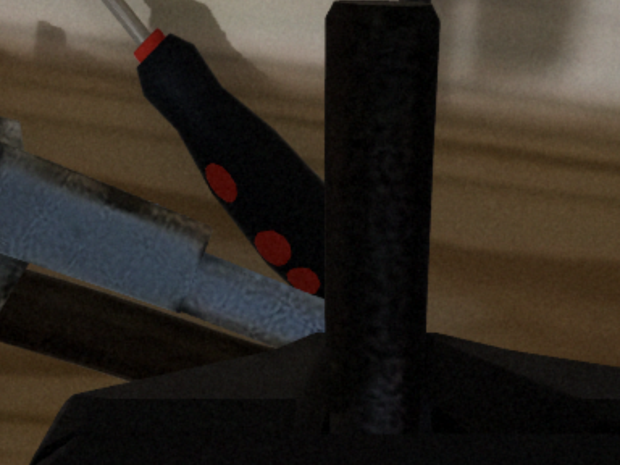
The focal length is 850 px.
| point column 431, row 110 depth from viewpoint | 0.121 m |
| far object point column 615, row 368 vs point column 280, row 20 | point column 280, row 20 |
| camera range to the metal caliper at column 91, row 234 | 0.228 m |
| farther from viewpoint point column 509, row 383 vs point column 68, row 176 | point column 68, row 176 |
